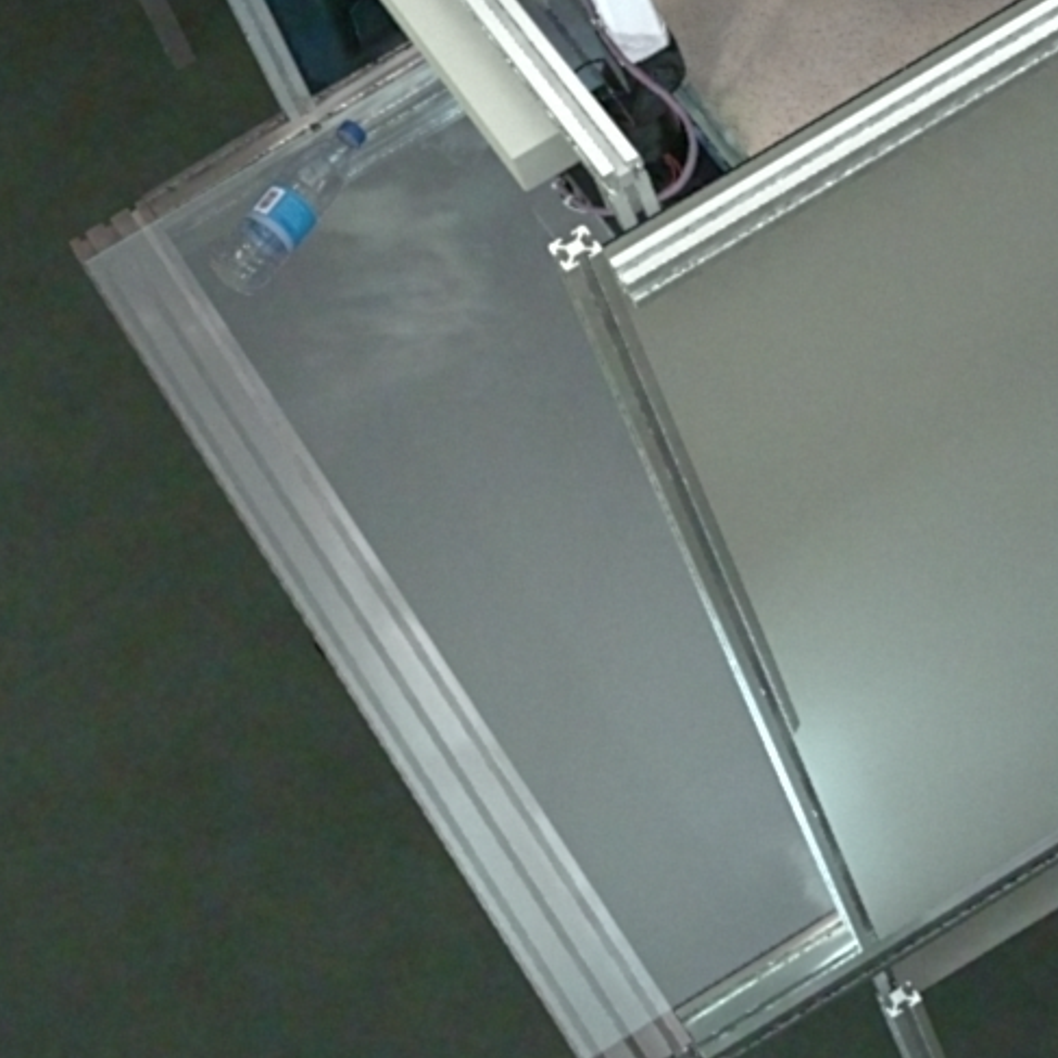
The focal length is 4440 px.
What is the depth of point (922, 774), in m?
3.698
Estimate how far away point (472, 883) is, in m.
3.974
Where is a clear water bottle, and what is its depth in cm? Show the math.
Location: (309, 192)
Endpoints: (225, 284), (351, 134)
Apparent size = sqrt((351 - 225)**2 + (284 - 134)**2) = 196 px
Actual size ~ 20.6 cm
Distance from the camera = focal length * actual size / apparent size = 4440 * 20.6 / 196 = 466.7 cm
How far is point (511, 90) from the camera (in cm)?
322.5
